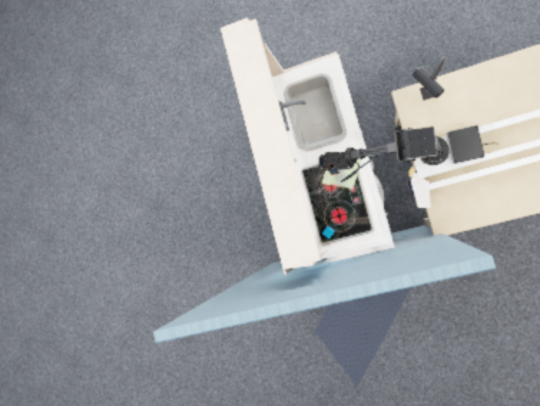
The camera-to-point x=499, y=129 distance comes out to 127cm.
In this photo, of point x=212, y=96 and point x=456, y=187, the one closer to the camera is point x=456, y=187.
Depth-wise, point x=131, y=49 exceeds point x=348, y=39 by 30cm.
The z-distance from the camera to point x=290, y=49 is 197cm.
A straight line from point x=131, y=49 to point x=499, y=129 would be 187cm long.
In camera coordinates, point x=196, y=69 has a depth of 210cm.
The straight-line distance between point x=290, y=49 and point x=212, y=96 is 46cm.
